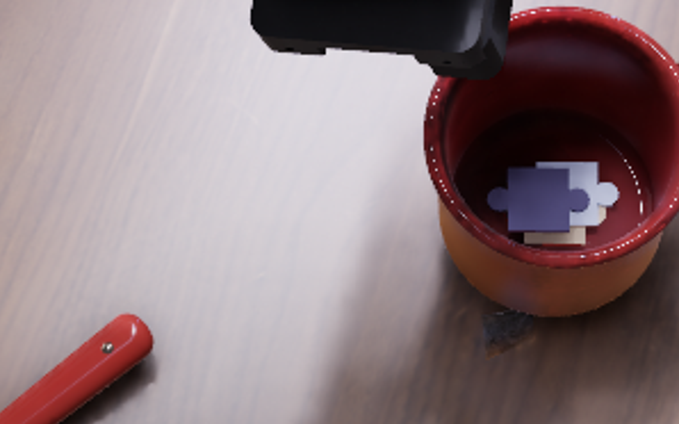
[request] From the camera, how far is the red cup near <630, 112>, in cm? No need to be exact.
[reply] Approx. 81 cm.
[request] Can you tell how far pixel <7, 215> is from the camera, in cm? No need to be exact.
[reply] Approx. 84 cm.
[request] Camera-to-pixel <445, 302> range, in cm? No need to be exact.
[reply] Approx. 82 cm.
[request] Estimate depth: pixel <598, 23>. I need it in cm. No need to be exact.
[reply] Approx. 77 cm.
